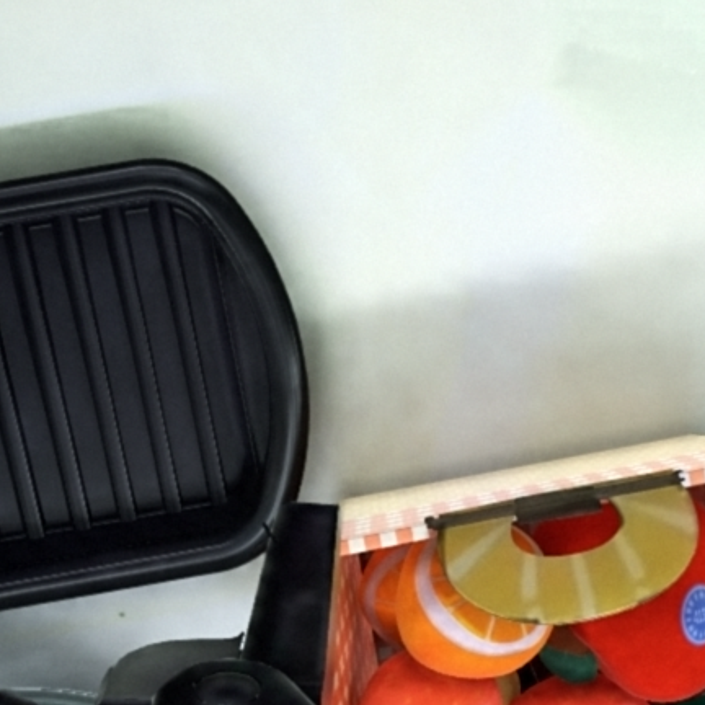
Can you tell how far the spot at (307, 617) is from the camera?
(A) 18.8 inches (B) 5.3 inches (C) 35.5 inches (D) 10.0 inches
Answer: (B)
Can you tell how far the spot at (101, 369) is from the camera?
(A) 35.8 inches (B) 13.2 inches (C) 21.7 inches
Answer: (C)
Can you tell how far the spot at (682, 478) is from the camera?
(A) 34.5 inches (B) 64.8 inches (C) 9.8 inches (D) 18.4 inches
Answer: (D)
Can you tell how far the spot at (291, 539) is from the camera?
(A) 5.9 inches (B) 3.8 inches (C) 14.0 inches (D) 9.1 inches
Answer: (A)
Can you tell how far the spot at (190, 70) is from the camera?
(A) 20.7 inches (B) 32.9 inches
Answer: (A)
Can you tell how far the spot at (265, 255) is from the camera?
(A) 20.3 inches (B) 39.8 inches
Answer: (A)
